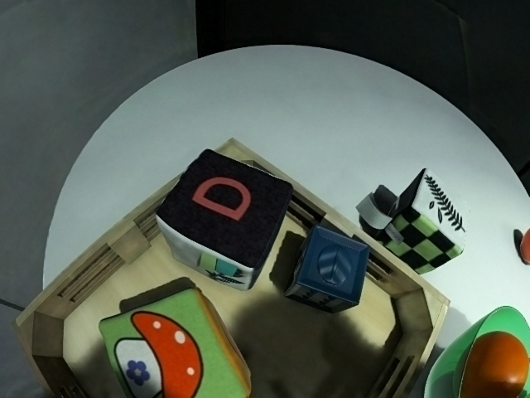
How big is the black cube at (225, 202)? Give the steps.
Real span ≈ 9.8 cm
Endpoints: (196, 271), (243, 162)
Span in the image = √((243 − 196)² + (271 − 162)²) = 119 px
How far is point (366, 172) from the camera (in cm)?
32.0
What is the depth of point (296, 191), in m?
0.222
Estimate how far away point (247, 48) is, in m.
0.522
